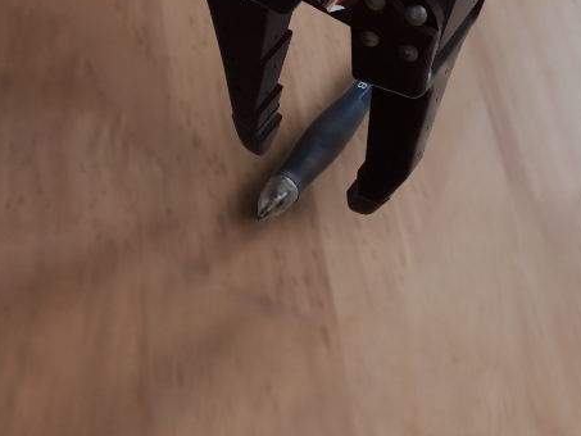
the point at (241, 402)/the point at (348, 54) farther from lens = point at (348, 54)
depth reading for the point at (459, 204) (mm) = 374
closest between the point at (458, 393) and the point at (289, 131) = point at (458, 393)
